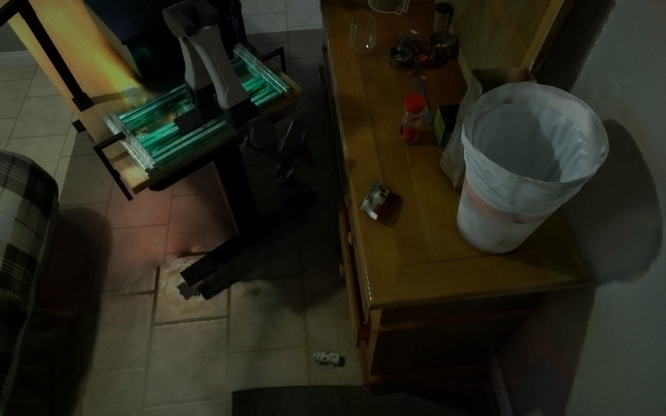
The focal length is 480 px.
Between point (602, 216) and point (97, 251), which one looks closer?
point (602, 216)

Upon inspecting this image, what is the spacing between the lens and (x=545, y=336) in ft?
4.368

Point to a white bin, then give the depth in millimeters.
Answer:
(546, 139), 974 millimeters

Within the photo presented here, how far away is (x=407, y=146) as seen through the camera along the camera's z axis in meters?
1.272

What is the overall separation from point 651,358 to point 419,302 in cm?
44.6

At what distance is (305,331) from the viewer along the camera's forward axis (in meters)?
1.888

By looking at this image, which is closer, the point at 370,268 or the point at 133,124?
the point at 370,268

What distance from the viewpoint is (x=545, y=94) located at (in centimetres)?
92.9

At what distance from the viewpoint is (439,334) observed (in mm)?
1410

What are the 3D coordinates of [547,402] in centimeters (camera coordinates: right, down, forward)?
(61.2, 55.5, 135.6)

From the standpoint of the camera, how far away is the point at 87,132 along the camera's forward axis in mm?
2508

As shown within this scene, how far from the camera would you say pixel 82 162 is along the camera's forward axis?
2392mm

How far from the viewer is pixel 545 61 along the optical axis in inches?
46.43

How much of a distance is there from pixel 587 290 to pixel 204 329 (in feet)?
4.570

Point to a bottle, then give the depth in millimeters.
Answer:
(408,135), 1245 millimeters

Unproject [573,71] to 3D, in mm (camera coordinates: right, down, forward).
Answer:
(539, -306, 1066)

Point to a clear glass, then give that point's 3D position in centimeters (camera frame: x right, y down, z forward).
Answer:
(363, 22), at (9.4, -56.6, 145.3)

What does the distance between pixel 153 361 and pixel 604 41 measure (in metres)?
1.774

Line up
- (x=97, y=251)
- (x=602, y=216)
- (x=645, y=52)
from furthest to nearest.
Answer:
(x=97, y=251), (x=602, y=216), (x=645, y=52)

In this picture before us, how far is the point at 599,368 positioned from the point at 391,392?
833 mm
